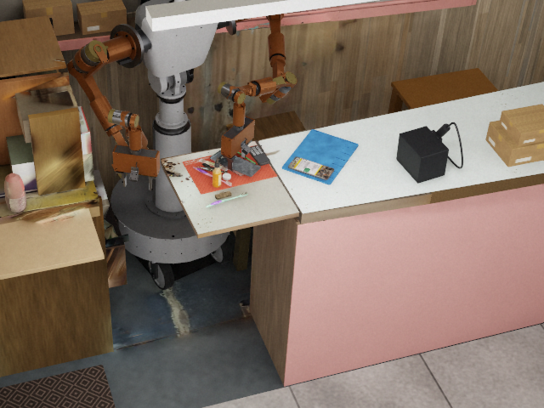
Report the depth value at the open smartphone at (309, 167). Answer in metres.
Looks like 3.85 m.
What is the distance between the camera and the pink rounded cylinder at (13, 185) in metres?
Maybe 3.63 m.
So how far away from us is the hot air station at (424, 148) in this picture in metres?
Roughly 3.78 m from the viewpoint.
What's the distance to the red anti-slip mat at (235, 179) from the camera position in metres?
The red anti-slip mat at (235, 179) sits about 3.79 m away.
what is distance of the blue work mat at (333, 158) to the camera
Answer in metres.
The depth is 3.91 m.
